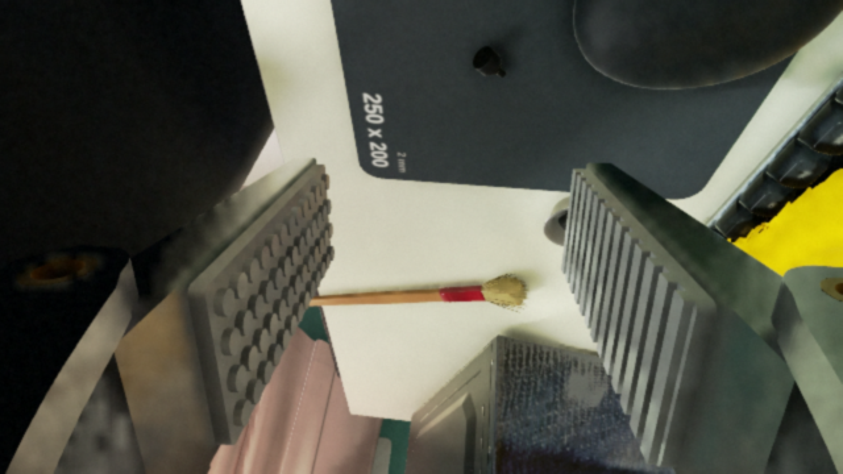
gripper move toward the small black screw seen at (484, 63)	right by 1.4 centimetres, up by 2.2 centimetres, forward by 13.6 centimetres
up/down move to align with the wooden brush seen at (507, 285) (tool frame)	down by 14.4 centimetres
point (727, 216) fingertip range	24.3 centimetres
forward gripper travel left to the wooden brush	24.9 centimetres
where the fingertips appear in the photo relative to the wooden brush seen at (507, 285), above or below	above
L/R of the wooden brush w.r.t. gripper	right
